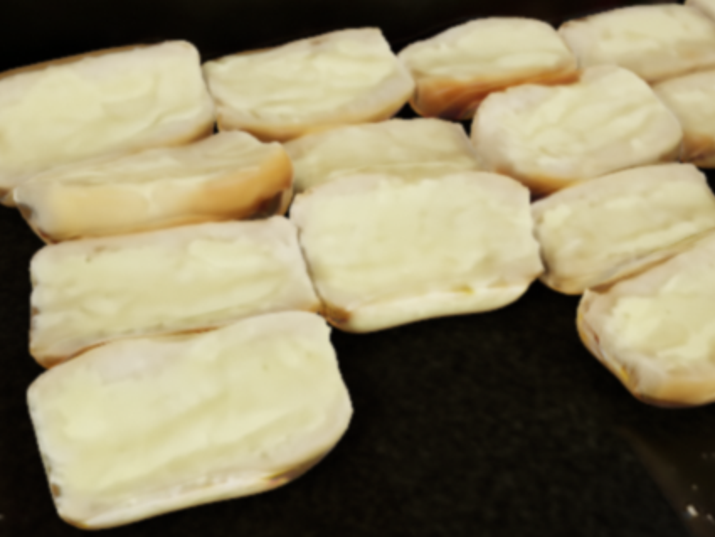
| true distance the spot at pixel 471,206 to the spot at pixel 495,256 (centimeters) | 2.7 |
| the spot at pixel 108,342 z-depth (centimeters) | 39.0 |
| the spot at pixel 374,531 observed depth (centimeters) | 39.0 |
